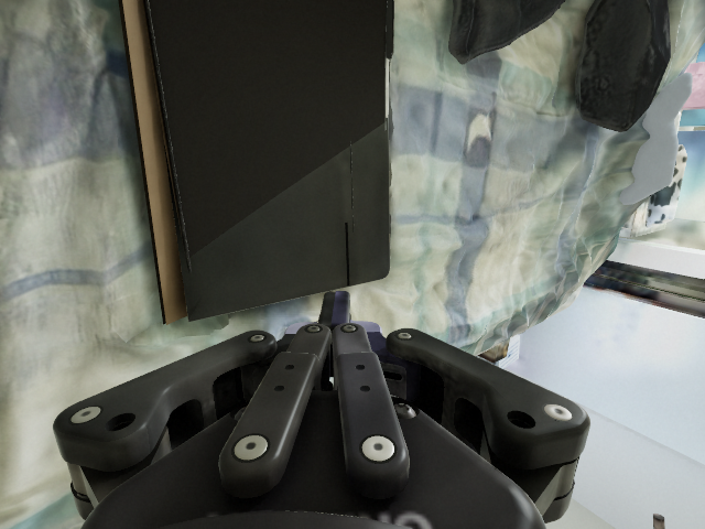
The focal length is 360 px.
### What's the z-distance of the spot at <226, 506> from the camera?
I'd estimate 0.065 metres.

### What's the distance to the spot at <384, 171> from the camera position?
Around 0.392 metres.

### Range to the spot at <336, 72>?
0.334 metres, roughly.

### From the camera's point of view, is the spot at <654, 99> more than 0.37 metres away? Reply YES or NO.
YES

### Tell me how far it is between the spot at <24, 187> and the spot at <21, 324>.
0.089 metres

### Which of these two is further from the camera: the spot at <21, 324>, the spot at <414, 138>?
It's the spot at <414, 138>.

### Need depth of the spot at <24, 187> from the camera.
About 0.217 metres from the camera.

